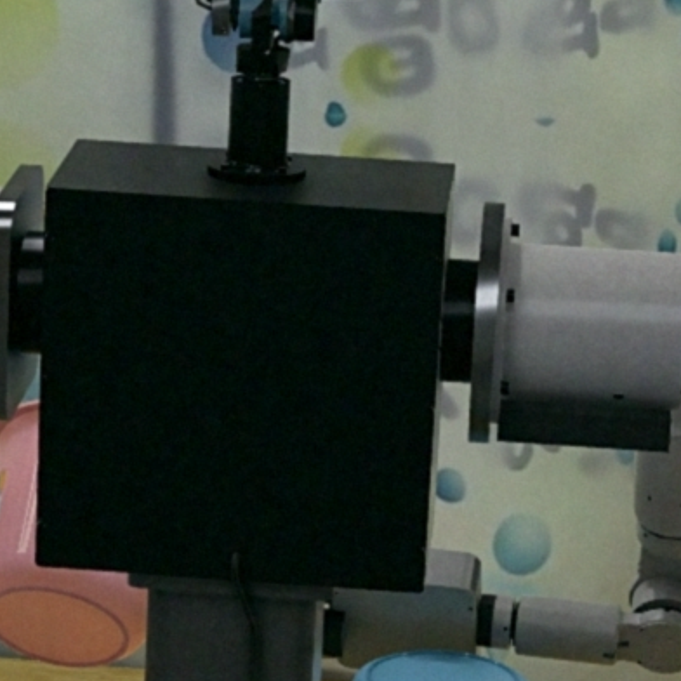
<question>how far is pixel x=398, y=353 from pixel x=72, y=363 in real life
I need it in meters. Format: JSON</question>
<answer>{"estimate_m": 0.23}</answer>
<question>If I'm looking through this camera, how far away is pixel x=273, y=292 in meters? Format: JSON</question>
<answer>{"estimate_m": 2.54}</answer>
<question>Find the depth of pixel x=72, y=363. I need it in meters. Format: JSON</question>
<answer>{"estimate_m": 2.56}</answer>
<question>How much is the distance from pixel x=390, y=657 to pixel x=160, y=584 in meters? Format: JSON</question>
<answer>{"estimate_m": 0.51}</answer>
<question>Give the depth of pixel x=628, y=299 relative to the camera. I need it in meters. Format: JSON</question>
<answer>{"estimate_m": 2.56}</answer>
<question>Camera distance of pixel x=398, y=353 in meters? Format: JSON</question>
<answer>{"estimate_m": 2.54}</answer>
